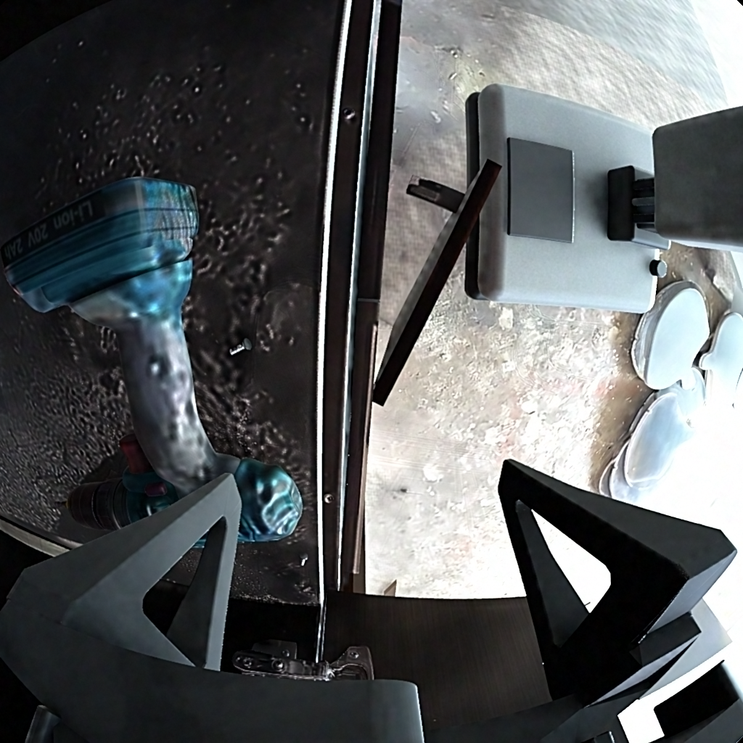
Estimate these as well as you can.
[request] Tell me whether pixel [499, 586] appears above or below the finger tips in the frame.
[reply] below
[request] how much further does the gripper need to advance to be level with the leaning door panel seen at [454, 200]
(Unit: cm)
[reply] 35.0 cm
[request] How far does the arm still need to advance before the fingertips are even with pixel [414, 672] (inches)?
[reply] 0.6 in
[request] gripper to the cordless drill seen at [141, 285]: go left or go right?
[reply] left
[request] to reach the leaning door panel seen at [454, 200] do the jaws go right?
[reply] yep
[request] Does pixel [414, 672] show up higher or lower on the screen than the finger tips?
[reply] lower
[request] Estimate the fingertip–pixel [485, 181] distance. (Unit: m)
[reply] 0.303 m
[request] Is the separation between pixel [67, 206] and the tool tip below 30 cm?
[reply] yep
